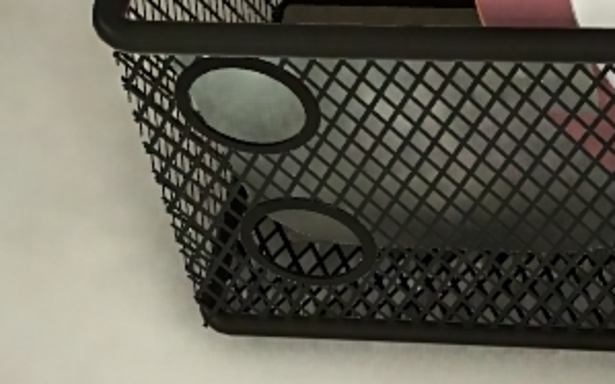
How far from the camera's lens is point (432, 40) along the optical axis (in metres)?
0.31

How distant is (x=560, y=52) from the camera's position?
0.30 meters

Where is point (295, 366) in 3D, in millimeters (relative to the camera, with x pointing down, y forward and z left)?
(23, 361, 2)

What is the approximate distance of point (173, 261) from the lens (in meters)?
0.38

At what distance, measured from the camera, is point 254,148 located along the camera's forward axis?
1.093 ft

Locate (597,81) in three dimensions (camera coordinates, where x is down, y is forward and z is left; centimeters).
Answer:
(-1.3, 31.1, -3.3)

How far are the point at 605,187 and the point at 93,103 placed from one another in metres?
0.10

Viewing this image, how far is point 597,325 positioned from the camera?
0.35 m

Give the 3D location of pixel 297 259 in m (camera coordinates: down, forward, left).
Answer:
(0.009, 0.370, 0.001)

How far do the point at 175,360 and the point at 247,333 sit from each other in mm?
11

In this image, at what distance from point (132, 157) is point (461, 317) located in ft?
0.20

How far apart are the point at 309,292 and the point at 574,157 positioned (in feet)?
0.14

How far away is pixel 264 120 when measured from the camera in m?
0.34

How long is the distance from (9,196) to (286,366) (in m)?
0.05

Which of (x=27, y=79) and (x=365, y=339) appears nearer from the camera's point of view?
(x=365, y=339)

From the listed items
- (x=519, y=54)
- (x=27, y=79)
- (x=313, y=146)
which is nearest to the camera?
(x=519, y=54)

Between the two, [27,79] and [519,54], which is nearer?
[519,54]

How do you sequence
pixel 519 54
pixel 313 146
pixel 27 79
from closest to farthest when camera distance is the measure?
pixel 519 54
pixel 313 146
pixel 27 79

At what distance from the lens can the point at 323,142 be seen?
1.123 feet

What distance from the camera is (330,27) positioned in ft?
1.03

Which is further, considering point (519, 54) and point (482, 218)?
point (482, 218)

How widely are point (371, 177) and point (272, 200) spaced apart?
15 mm

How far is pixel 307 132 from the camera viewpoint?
0.33 m
